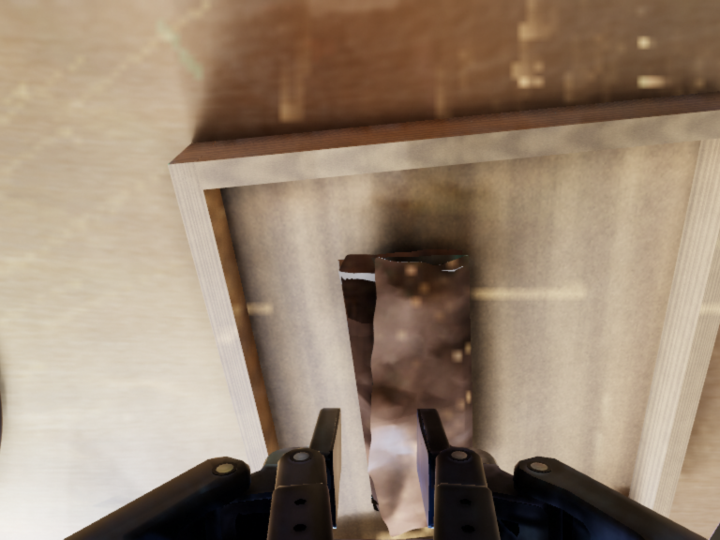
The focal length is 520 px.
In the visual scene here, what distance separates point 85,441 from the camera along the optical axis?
0.221m

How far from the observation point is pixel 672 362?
0.191 metres

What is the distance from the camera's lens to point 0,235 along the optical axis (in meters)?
0.179

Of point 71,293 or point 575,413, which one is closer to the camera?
point 71,293

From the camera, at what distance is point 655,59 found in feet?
0.521

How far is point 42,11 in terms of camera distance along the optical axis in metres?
0.148

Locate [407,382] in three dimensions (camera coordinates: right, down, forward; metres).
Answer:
(0.017, 0.039, 0.180)

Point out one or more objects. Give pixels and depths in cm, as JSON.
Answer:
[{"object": "wooden tray wall", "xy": [251, 389], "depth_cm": 18.0}]

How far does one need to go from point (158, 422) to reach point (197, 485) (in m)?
0.110

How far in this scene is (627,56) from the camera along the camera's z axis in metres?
0.158

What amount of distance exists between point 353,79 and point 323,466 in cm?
11.2

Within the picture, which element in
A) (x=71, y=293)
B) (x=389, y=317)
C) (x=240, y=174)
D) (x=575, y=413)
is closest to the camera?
(x=240, y=174)

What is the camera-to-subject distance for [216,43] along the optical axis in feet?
0.503

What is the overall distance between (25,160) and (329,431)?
129 mm

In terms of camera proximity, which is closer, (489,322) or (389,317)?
(389,317)

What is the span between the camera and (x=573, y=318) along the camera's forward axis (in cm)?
19.2

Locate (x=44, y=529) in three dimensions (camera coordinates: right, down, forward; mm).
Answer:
(-148, 121, 245)

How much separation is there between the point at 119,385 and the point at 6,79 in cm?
11.6
